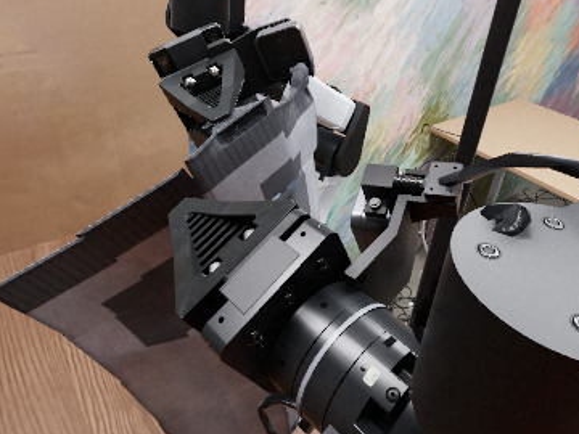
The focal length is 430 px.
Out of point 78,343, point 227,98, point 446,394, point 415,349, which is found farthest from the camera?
point 78,343

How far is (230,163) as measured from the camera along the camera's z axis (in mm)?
320

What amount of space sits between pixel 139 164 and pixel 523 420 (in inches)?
45.24

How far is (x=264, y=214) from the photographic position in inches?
7.89

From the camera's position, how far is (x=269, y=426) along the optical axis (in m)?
0.193

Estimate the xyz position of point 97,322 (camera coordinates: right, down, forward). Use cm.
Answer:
(-14.9, 8.2, 36.1)

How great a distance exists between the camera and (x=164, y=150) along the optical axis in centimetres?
116.0

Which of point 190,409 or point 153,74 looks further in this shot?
point 153,74

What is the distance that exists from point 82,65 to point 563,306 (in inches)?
41.36

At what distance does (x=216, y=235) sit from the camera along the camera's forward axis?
0.725 ft

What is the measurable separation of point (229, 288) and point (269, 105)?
188mm

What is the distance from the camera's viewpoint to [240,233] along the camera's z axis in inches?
8.51

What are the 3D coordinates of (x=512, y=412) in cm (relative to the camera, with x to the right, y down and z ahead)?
(4.9, 4.3, 9.4)

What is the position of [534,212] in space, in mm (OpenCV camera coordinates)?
(70, -1, 117)

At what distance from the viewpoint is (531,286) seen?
0.094m

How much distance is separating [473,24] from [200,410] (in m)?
1.730

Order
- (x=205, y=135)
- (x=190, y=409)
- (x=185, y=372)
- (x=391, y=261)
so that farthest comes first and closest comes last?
(x=190, y=409) > (x=185, y=372) > (x=205, y=135) > (x=391, y=261)

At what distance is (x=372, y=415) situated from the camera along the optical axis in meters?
0.163

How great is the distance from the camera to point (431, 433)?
121 mm

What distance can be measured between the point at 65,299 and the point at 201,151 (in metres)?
0.149

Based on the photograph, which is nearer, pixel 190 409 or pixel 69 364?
pixel 190 409

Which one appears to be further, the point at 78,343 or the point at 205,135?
the point at 78,343

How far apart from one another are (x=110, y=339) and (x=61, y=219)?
0.842 m
